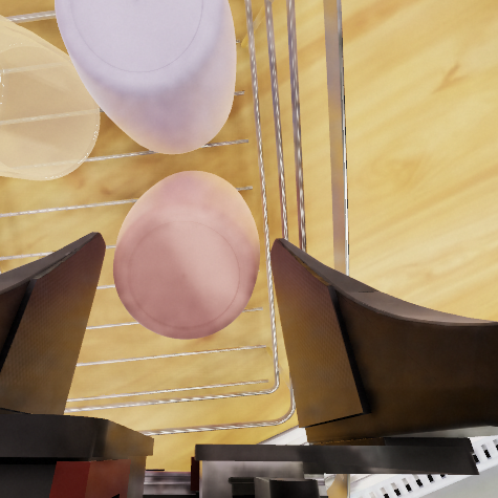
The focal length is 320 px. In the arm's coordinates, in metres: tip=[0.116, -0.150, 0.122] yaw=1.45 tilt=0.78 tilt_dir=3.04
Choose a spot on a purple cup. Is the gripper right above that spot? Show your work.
Purple cup: at (152, 9)
Going straight down, the gripper lands at: (196, 207)
Error right in the picture ~ -0.011 m
Error up in the picture ~ 0.075 m
Picture right, in the arm's axes = (cos(yaw), sin(yaw)) = (cos(1.45), sin(1.45)) = (0.121, 0.993)
Picture up, in the arm's axes = (-sin(yaw), cos(yaw)) = (-0.993, 0.121)
Move = error right * picture right + error up * picture up = -0.011 * (0.121, 0.993) + 0.075 * (-0.993, 0.121) = (-0.076, -0.002) m
New position = tip + move = (0.116, -0.150) + (-0.076, -0.002) = (0.040, -0.152) m
Distance to move = sqrt((-0.076)**2 + (-0.002)**2) = 0.076 m
Lined up (within 0.02 m)? 0.076 >= 0.02, so no
